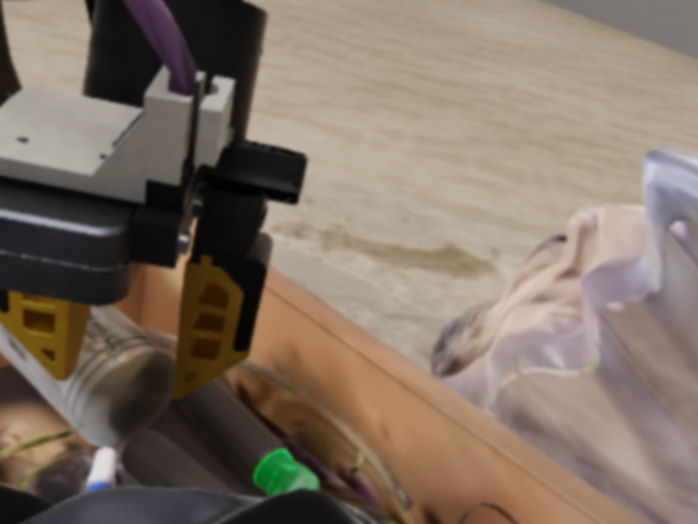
Operator: distance camera the spot at (89,80)
Report lengths in centimeters. A rough figure will do. Answer in a sentence.
Robot: From where the picture was taken, the spot at (89,80) is about 25 cm away.
Operator: What distance separates the spot at (655,328) from the camera? Report lengths in centimeters. A rough figure will do. Answer in a sentence.
Robot: The spot at (655,328) has a depth from the camera of 33 cm.
Operator: Let me know the depth of the spot at (345,481). Report lengths in centimeters. A rough figure will do. Answer in a sentence.
Robot: The spot at (345,481) appears at a camera distance of 41 cm.
Operator: By what amount is the spot at (347,366) deeper than the spot at (93,521)? Report lengths in centimeters. A rough figure will do. Answer in a sentence.
Robot: The distance from the camera to the spot at (347,366) exceeds that to the spot at (93,521) by 21 cm.
Operator: I'd like to know which is nearer the camera: the spot at (697,456) or the spot at (267,182). Answer in a sentence.
Robot: In the comparison between the spot at (697,456) and the spot at (267,182), the closer to the camera is the spot at (267,182).
Operator: From the spot at (345,481), how far is the spot at (267,182)? Report lengths in centimeters. A rough figure will do. Answer in a sentence.
Robot: A string stretched from the spot at (345,481) to the spot at (267,182) would measure 22 cm.
